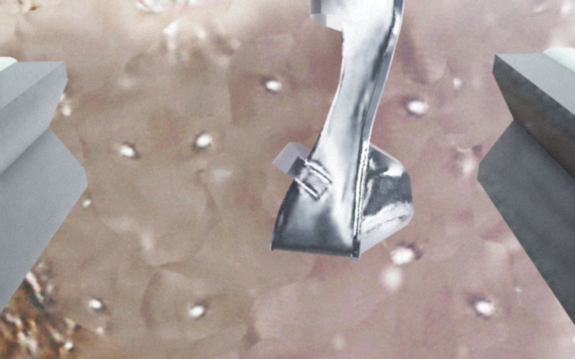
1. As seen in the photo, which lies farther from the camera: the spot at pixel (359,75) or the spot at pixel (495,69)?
spot at pixel (359,75)
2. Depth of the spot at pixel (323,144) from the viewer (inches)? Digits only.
12.8
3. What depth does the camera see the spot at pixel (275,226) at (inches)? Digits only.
13.6
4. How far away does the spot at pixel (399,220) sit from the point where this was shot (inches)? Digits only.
13.3
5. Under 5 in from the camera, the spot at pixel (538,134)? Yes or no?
yes
